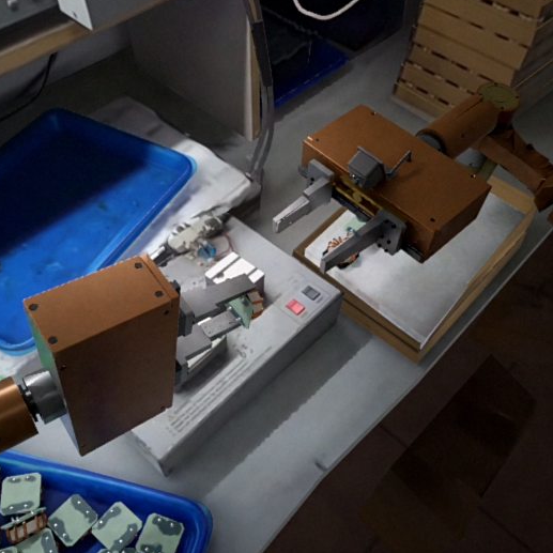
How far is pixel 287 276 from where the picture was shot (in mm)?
622

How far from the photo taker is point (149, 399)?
1.342 ft

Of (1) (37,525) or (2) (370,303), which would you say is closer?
(1) (37,525)

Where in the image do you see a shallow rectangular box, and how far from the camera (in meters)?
(502, 188), 0.721 meters

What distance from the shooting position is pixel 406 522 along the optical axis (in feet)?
3.32

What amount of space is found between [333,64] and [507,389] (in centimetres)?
70.3

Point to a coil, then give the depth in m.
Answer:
[249, 310], 0.420 m

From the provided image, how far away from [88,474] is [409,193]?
0.40 m

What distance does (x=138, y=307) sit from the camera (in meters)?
0.32

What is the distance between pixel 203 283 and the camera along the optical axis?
0.61m

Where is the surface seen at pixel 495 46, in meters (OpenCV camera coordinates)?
(0.307, -0.322, 0.768)

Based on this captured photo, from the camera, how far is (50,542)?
47.2 centimetres

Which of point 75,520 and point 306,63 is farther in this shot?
point 306,63

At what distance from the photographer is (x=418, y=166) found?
490mm

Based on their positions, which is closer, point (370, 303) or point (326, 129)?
point (326, 129)

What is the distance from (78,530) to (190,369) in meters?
0.18

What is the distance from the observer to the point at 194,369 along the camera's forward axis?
534 mm

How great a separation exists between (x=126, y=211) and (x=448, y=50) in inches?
21.14

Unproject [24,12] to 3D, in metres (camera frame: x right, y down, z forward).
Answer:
(-0.232, -0.242, 0.493)
